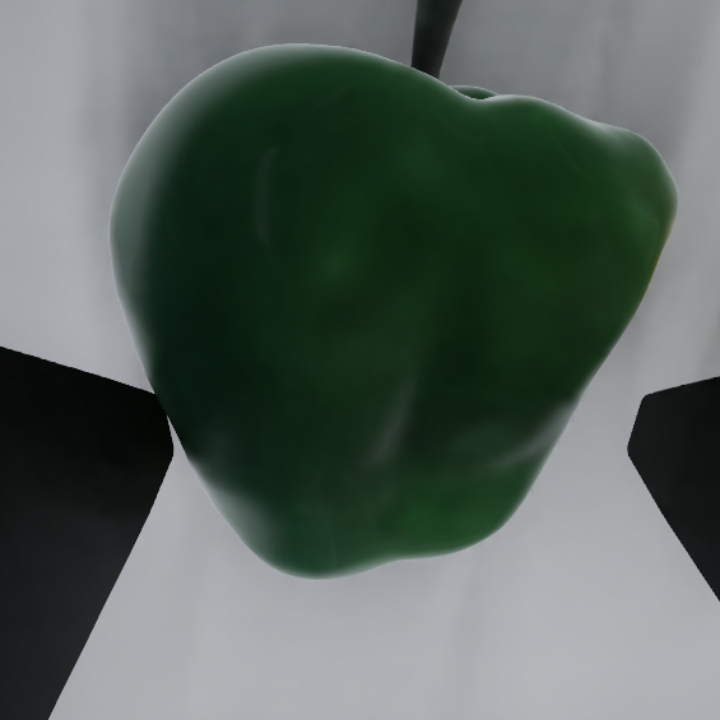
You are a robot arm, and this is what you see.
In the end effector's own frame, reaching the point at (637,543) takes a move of 75 millimetres right, 80 millimetres down and 43 millimetres forward.
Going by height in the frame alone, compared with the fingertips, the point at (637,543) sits lower.
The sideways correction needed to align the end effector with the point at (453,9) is 6 millimetres right.
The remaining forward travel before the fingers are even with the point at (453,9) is 16 millimetres.
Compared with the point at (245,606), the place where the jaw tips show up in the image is higher.
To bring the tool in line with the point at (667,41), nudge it right.
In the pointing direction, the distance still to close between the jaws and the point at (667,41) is 80 millimetres.
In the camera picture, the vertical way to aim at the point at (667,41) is up.
